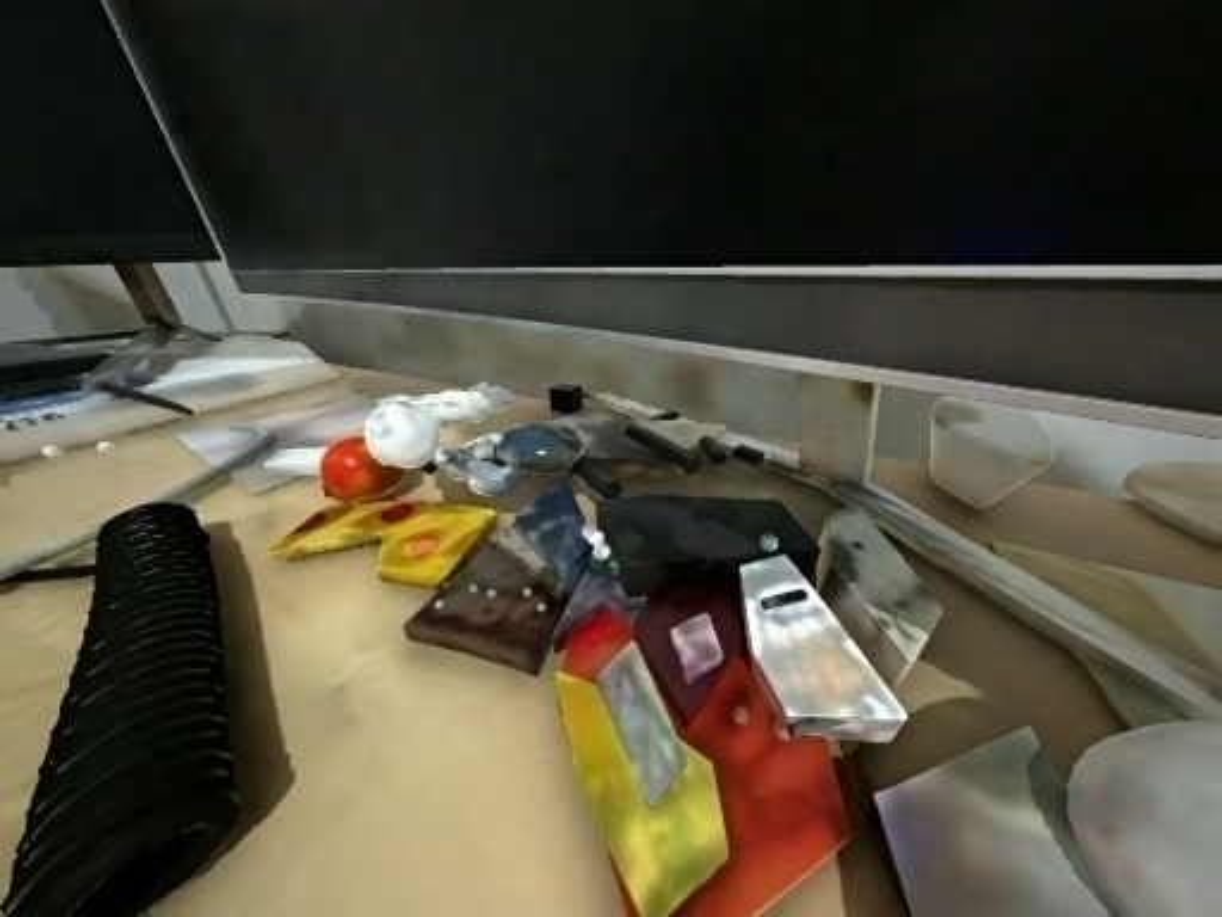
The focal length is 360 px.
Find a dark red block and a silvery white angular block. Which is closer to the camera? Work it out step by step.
Dark red block: pixel (695, 622), depth ≈ 10.6 cm
Silvery white angular block: pixel (829, 677), depth ≈ 8.5 cm
Depths: 8.5 < 10.6
Closer: silvery white angular block
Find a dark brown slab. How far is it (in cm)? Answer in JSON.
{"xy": [509, 600], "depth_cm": 12.3}
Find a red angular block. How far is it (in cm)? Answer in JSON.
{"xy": [741, 813], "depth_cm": 7.5}
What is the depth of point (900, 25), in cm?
4.1
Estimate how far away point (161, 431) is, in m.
0.27
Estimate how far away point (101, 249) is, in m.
0.26
